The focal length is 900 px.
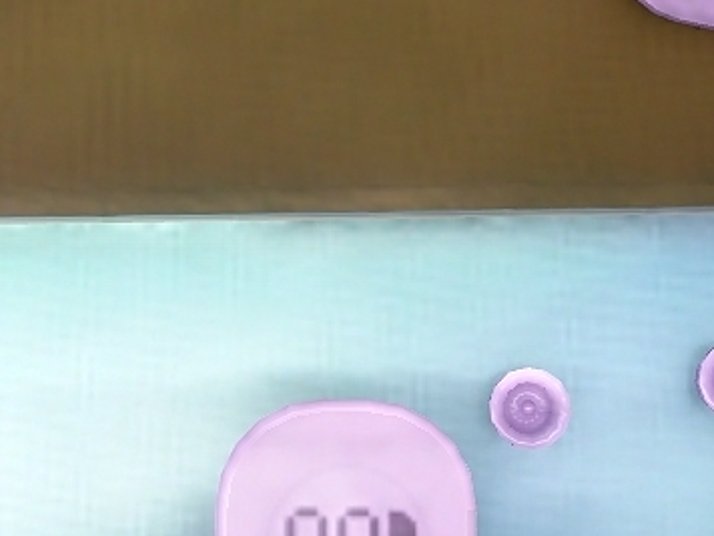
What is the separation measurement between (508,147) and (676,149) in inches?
0.95

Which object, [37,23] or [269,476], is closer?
[269,476]

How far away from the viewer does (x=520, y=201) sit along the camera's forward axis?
0.132 m

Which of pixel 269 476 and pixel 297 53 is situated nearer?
pixel 269 476

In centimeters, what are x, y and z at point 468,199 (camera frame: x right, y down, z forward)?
(1.6, -1.0, 13.1)

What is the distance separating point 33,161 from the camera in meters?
0.124

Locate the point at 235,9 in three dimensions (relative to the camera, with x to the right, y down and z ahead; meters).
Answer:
(-0.018, -0.037, 0.130)

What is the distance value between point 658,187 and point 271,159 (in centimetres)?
5.5

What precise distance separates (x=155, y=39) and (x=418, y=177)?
0.140ft

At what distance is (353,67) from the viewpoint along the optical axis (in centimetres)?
13.1

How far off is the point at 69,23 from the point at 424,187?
56mm

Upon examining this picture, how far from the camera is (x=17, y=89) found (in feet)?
0.410

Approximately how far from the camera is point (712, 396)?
13.5 cm

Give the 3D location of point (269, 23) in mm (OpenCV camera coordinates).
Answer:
(-13, -35, 131)

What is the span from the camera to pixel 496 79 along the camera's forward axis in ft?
0.439

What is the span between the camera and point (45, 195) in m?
0.124

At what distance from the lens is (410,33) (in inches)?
5.24

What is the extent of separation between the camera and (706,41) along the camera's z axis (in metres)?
0.138
